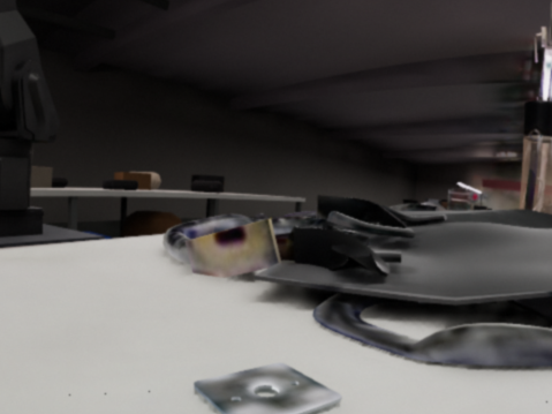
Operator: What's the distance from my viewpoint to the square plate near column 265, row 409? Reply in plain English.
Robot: About 0.070m from the camera.
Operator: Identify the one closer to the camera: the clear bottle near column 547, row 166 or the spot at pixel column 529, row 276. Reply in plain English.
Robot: The nearer one is the spot at pixel column 529, row 276.
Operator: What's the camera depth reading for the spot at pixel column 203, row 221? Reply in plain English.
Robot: Roughly 0.275m.
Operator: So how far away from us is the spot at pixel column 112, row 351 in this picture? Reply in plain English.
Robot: Around 0.095m.
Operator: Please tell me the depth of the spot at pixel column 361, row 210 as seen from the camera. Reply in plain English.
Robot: The spot at pixel column 361, row 210 sits about 0.283m away.
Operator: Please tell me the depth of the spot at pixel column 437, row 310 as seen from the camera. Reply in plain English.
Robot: Roughly 0.151m from the viewpoint.
